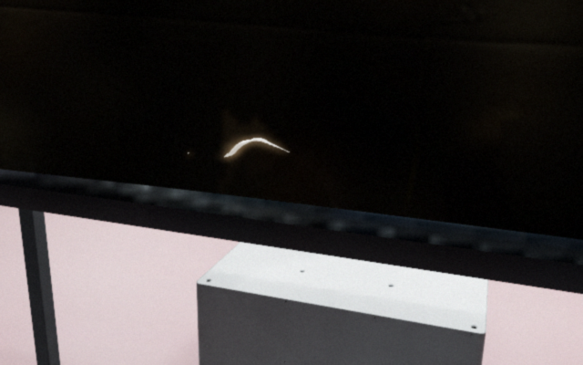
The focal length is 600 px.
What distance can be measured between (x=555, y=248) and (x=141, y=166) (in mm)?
416

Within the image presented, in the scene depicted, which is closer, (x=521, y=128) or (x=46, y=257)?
(x=521, y=128)

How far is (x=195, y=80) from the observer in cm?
59.2

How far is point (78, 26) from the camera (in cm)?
61.5

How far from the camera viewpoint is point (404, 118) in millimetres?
536

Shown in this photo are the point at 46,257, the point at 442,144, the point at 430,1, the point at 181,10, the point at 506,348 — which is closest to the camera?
the point at 430,1

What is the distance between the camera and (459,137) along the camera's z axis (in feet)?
1.726

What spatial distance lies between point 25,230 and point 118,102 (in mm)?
742

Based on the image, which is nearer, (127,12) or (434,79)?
(434,79)

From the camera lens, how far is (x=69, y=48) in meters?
0.626

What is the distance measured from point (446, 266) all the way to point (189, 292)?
1.581 meters

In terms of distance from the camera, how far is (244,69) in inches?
22.47

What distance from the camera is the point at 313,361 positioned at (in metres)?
1.148

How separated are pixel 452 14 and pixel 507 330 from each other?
59.72 inches

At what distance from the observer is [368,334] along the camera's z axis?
1.094m

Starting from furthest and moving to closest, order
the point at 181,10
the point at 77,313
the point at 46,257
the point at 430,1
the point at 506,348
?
the point at 77,313
the point at 506,348
the point at 46,257
the point at 181,10
the point at 430,1

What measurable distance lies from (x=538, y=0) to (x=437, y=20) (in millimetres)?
79

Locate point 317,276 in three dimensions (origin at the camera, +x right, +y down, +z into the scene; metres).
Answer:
(0.054, 0.193, 1.230)

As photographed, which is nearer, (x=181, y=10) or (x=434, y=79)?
(x=434, y=79)

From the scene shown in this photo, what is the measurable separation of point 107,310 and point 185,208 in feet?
4.640

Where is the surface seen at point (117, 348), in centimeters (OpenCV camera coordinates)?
(-48.5, 46.2, 166.4)

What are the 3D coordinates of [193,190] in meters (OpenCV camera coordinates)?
(-0.104, 0.008, 0.635)

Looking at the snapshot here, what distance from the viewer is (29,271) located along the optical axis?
4.172 feet
